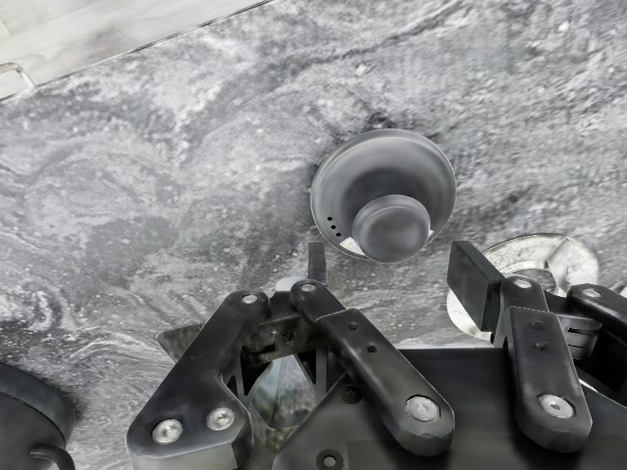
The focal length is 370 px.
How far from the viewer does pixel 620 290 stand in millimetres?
263

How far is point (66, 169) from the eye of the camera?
21.3 cm

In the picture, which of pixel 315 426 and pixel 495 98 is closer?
pixel 315 426

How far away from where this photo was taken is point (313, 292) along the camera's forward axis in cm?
11.8

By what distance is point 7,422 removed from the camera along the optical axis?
11.43 inches

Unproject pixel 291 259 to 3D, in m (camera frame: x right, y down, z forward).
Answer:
(-0.014, 0.016, 0.248)

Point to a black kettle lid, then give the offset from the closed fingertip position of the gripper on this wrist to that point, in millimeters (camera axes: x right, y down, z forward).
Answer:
(375,184), offset (0, -37, 24)

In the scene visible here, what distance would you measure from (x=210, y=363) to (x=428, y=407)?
1.97 inches

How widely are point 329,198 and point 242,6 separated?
2.950 feet

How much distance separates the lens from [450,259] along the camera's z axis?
0.543 feet

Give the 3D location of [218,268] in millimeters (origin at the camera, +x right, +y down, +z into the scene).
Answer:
(-65, 23, 254)

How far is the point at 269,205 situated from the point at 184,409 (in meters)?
0.158

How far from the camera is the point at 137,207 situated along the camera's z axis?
0.744ft

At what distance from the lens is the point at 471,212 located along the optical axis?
0.227 meters

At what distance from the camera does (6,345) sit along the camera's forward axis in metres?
0.299

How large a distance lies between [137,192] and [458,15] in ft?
0.631

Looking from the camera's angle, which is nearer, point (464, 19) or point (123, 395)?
point (464, 19)

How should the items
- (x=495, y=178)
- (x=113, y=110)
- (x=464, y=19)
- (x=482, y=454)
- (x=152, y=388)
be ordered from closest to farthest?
1. (x=482, y=454)
2. (x=464, y=19)
3. (x=113, y=110)
4. (x=495, y=178)
5. (x=152, y=388)
